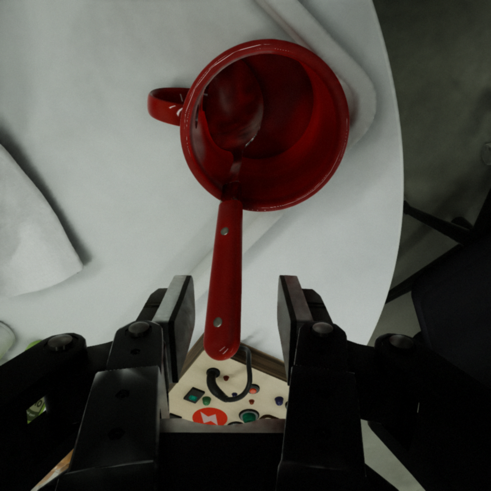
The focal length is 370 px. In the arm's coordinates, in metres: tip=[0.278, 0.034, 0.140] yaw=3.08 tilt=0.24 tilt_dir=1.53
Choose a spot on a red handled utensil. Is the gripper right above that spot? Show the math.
Red handled utensil: at (239, 121)
Going straight down, the gripper lands at: (237, 210)
Error right in the picture ≈ 0.001 m
Error up in the picture ≈ 0.031 m
Picture right, in the arm's axes = (cos(yaw), sin(yaw)) = (cos(3.08), sin(3.08)) = (-0.998, 0.062)
Picture up, in the arm's axes = (-sin(yaw), cos(yaw)) = (-0.062, -0.998)
Move = error right × picture right + error up × picture up = 0.001 × (-0.998, 0.062) + 0.031 × (-0.062, -0.998) = (-0.003, -0.031) m
Target = tip + move = (0.278, 0.034) + (-0.003, -0.031) = (0.275, 0.003) m
Distance to move = √((-0.003)² + (-0.031)²) = 0.031 m
Lined up (within 0.02 m)? 0.031 ≥ 0.02, so no
